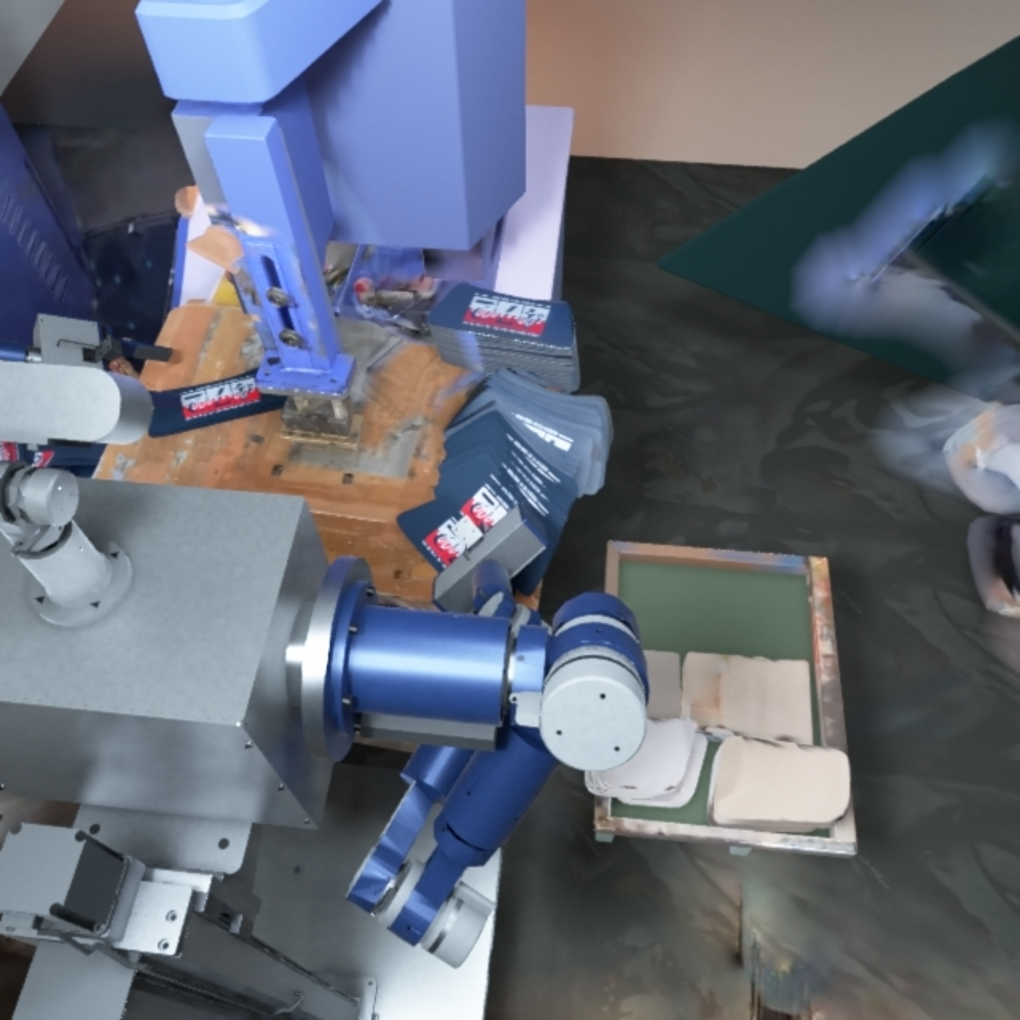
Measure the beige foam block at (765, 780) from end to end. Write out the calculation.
Actual size ≈ 19.5 cm
Edges: (715, 775), (849, 790)
Size in the image = √((849 - 715)² + (790 - 775)²) = 135 px
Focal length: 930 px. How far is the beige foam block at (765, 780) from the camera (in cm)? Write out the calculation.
Depth = focal length · actual size / size in the image = 930 · 19.5 / 135 = 134.3 cm
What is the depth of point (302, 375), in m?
1.218
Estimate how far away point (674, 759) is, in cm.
138.7
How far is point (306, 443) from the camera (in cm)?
140.0
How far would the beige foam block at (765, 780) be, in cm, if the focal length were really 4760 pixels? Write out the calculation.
Depth = focal length · actual size / size in the image = 4760 · 19.5 / 135 = 687.6 cm
